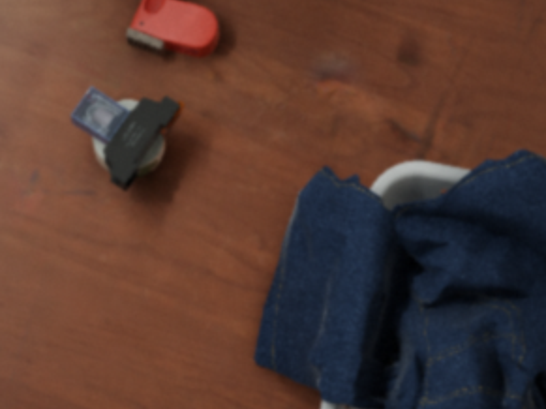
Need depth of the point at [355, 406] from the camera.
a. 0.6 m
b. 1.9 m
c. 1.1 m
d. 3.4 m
b

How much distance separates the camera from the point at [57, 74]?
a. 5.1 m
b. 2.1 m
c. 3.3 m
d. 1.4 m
b

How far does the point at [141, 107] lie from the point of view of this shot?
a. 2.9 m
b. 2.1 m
b

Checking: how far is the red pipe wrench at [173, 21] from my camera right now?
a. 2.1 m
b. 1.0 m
a

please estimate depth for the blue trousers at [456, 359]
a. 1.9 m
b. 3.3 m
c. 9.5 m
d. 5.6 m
a

